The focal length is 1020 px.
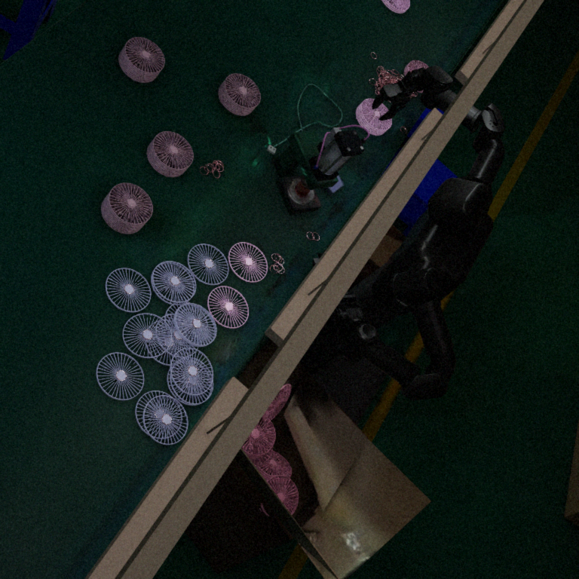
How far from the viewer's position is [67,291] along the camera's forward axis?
2.885 meters

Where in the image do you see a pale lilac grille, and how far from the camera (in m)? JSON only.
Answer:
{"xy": [129, 291], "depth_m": 2.976}

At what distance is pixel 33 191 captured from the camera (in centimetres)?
296.7

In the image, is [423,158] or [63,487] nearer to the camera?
[423,158]

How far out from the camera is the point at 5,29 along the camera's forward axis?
393.7cm

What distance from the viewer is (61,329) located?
9.266 ft

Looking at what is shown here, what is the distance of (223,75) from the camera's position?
3.569m

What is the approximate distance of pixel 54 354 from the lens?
9.126 feet

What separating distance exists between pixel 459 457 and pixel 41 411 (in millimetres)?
2229

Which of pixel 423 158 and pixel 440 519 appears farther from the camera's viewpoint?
pixel 440 519

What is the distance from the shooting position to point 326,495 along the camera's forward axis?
327.3cm

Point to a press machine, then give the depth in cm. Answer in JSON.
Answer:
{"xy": [348, 143], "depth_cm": 321.8}

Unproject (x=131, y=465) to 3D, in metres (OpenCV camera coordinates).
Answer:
(-0.426, 0.475, 2.760)

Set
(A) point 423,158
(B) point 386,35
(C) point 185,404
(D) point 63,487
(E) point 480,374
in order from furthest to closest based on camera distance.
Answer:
(E) point 480,374
(B) point 386,35
(C) point 185,404
(D) point 63,487
(A) point 423,158

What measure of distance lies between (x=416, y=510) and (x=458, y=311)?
1626 mm

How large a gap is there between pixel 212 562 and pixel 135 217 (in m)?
1.286

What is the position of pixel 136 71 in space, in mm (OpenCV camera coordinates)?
(-496, -704, 3309)

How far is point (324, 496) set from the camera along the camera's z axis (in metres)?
3.265

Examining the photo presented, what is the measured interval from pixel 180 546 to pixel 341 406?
792mm
